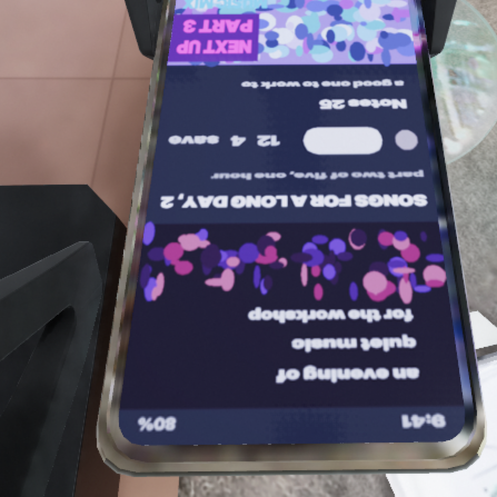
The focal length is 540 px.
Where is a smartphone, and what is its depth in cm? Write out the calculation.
Pixel: (345, 254)
Opposite edges: (132, 192), (451, 192)
Apparent size = 451 - 132 = 319 px
Real size: about 7.2 cm
Distance = focal length * real size / apparent size = 540 * 7.2 / 319 = 12.2 cm
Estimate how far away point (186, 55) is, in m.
0.142
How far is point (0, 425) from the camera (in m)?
0.100
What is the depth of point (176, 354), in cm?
10.6
